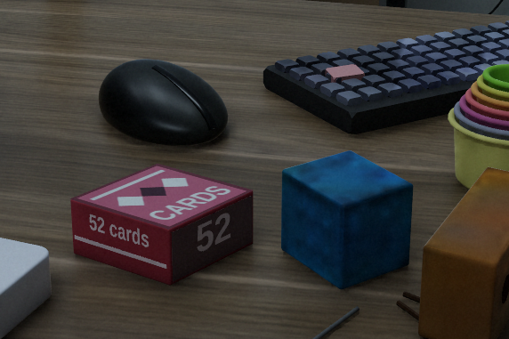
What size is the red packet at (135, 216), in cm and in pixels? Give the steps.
Real size ≈ 10.2 cm
Edge pixels: (70, 198), (246, 247)
Apparent size = √((246 − 70)² + (247 − 198)²) = 183 px
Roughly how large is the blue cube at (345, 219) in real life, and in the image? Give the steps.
Real size ≈ 7.4 cm
Edge pixels: (281, 219), (410, 219)
Apparent size = 410 − 281 = 129 px
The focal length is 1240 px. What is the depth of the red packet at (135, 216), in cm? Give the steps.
Depth = focal length × real size ÷ apparent size = 1240 × 10.2 ÷ 183 = 69.1 cm
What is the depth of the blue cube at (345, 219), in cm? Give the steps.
Depth = focal length × real size ÷ apparent size = 1240 × 7.4 ÷ 129 = 71.1 cm
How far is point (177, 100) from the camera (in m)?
0.850
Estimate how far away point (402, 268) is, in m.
0.696
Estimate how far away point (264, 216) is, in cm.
75.1
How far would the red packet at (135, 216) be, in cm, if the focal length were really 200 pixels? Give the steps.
Depth = focal length × real size ÷ apparent size = 200 × 10.2 ÷ 183 = 11.1 cm
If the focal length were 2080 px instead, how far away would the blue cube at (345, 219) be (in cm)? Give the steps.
Depth = focal length × real size ÷ apparent size = 2080 × 7.4 ÷ 129 = 119.3 cm
